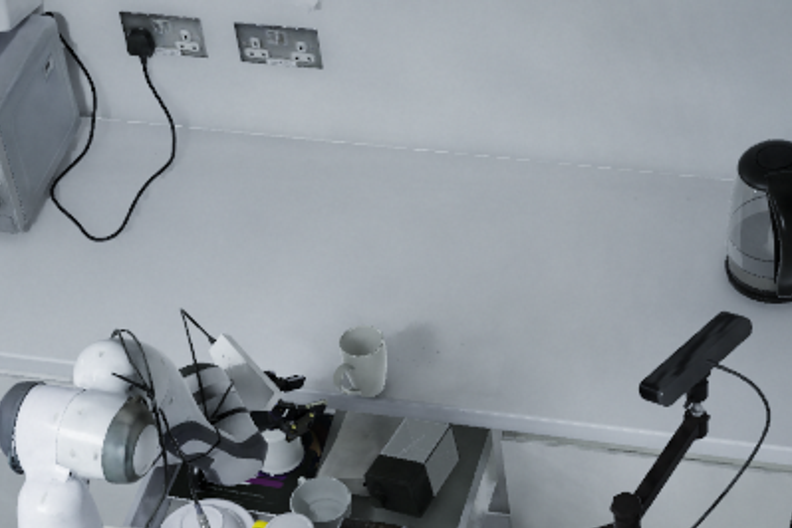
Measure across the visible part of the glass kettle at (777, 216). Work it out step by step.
Real size ≈ 24.1 cm
Endpoints: (777, 138), (777, 291)
Apparent size = 291 - 138 = 153 px
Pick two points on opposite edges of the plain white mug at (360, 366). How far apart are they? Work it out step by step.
Real size ≈ 10.9 cm
Endpoints: (357, 394), (366, 325)
Apparent size = √((366 - 357)² + (394 - 325)²) = 70 px
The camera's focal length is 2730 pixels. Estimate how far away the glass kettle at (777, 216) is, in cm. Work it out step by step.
Distance = focal length × real size / apparent size = 2730 × 24.1 / 153 = 430.0 cm
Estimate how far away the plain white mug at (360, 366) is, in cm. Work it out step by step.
Distance = focal length × real size / apparent size = 2730 × 10.9 / 70 = 425.1 cm
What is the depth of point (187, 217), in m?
4.60
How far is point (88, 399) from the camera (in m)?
3.52
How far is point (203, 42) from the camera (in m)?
4.60
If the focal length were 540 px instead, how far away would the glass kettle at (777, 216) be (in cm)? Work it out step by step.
Distance = focal length × real size / apparent size = 540 × 24.1 / 153 = 85.1 cm
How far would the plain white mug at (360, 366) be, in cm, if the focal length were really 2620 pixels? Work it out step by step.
Distance = focal length × real size / apparent size = 2620 × 10.9 / 70 = 408.0 cm
